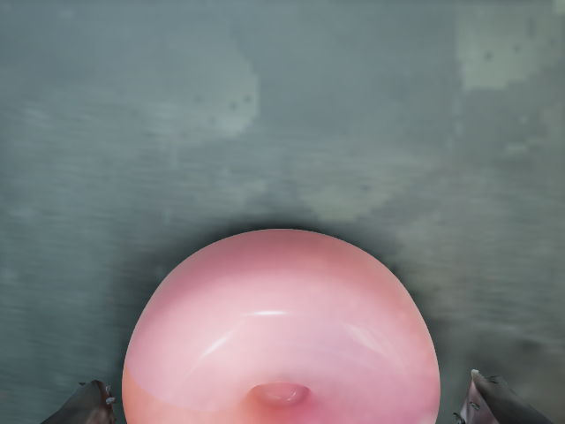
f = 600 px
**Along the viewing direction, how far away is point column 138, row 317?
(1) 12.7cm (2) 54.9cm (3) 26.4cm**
(1) 12.7cm

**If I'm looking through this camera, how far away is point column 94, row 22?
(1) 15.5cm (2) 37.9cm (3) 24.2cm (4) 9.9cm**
(4) 9.9cm

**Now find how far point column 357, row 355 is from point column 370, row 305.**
0.8cm

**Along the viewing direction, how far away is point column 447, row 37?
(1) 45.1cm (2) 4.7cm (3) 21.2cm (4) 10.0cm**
(4) 10.0cm

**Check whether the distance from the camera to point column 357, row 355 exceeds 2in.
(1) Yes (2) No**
(1) Yes

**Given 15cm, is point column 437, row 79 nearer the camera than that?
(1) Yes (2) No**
(1) Yes

